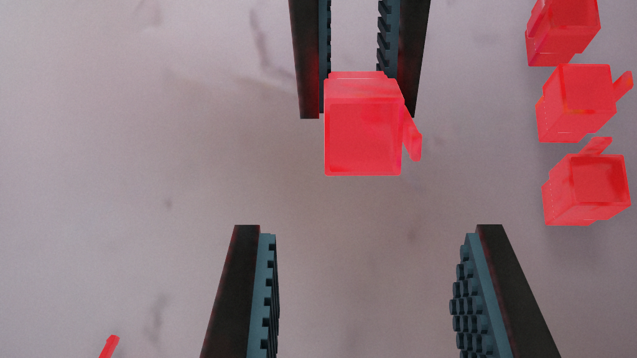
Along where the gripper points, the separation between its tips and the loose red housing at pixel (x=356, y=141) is 1.5 inches.
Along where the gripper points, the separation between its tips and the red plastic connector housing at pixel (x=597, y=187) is 3.0 inches.
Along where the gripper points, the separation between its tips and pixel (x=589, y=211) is 2.4 inches.
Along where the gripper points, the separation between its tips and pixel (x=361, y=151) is 1.4 inches.
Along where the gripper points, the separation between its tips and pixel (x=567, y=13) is 5.2 inches.
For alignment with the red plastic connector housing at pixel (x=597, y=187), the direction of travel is right.
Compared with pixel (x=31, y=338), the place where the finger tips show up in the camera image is higher.
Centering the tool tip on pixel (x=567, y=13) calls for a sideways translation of 3.2 inches right.
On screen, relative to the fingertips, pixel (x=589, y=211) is higher.
